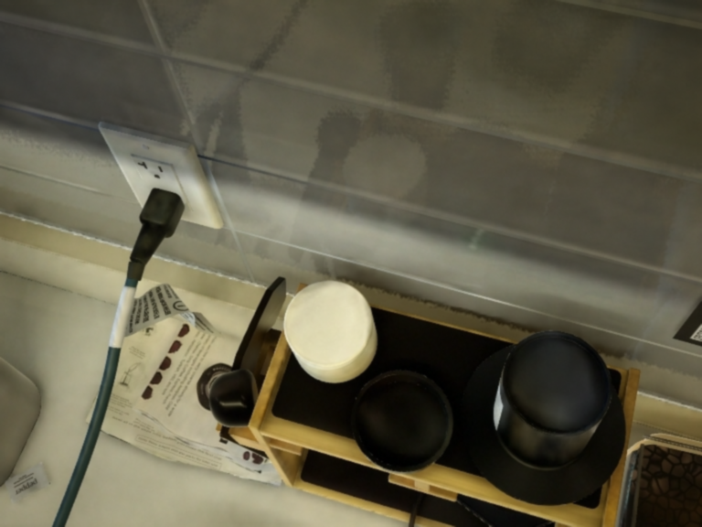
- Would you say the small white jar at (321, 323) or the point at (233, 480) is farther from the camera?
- The point at (233, 480)
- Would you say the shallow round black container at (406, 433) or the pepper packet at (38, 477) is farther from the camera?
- The pepper packet
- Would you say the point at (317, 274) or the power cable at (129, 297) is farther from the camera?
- The point at (317, 274)
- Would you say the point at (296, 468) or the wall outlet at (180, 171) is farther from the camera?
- The point at (296, 468)
